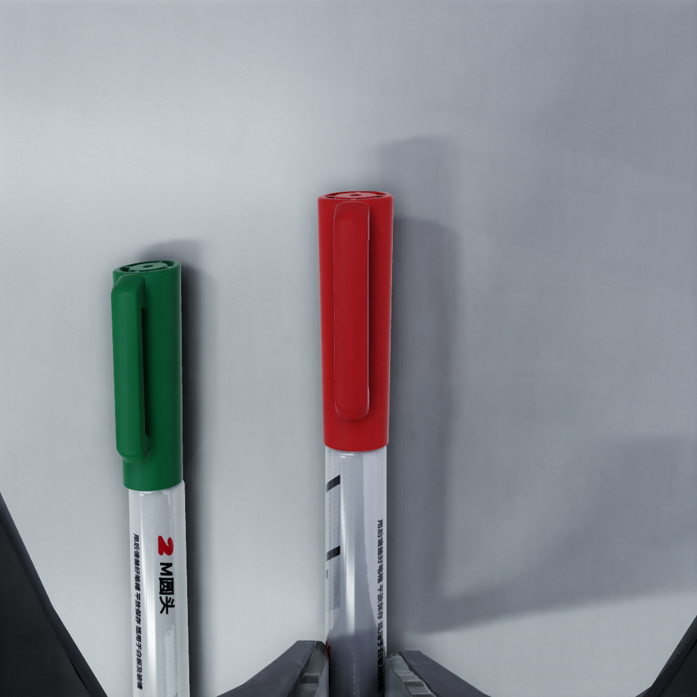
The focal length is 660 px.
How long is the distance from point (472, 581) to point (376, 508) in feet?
0.119

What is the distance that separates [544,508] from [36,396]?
102 millimetres

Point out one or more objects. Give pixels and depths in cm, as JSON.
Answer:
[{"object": "white pen", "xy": [345, 497], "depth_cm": 10.6}, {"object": "red pen cap", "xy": [352, 418], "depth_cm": 10.2}, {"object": "green pen cap", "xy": [135, 345], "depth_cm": 11.3}]

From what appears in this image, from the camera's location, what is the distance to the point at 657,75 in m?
0.120

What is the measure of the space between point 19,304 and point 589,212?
0.110m

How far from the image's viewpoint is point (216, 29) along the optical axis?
12.2 cm

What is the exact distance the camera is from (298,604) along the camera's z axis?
0.132 meters

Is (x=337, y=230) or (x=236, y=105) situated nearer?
(x=337, y=230)

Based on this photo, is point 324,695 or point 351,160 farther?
point 351,160

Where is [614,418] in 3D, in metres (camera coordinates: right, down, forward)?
(0.051, 0.013, 0.126)

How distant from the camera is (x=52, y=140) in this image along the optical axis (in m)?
0.126

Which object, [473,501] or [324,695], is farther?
[473,501]

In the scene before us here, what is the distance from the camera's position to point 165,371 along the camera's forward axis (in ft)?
0.387

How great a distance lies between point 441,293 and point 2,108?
0.090 metres

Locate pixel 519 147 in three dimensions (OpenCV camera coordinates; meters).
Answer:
(0.031, -0.037, 0.122)

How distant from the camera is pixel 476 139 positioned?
0.122 m

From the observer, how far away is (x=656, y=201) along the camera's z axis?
0.399 ft

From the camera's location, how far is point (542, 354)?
125 mm
